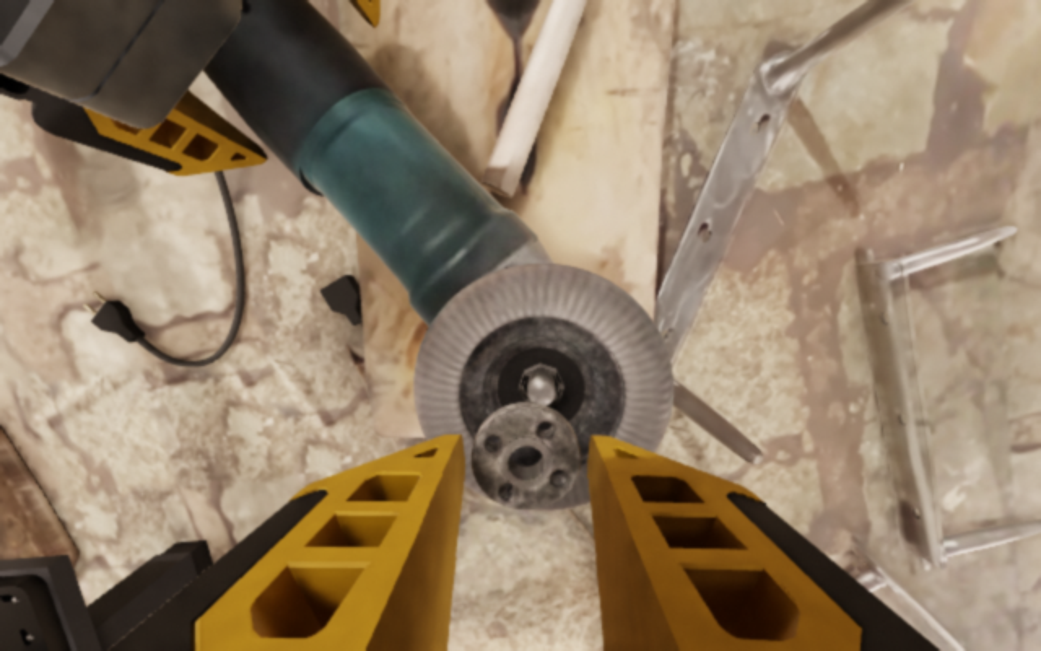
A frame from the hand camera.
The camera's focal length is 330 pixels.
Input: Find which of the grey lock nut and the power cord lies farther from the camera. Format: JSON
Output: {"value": "power cord"}
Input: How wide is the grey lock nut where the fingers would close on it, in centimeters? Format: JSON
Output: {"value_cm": 3.0}
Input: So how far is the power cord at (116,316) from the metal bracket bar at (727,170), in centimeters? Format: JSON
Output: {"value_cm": 63.3}
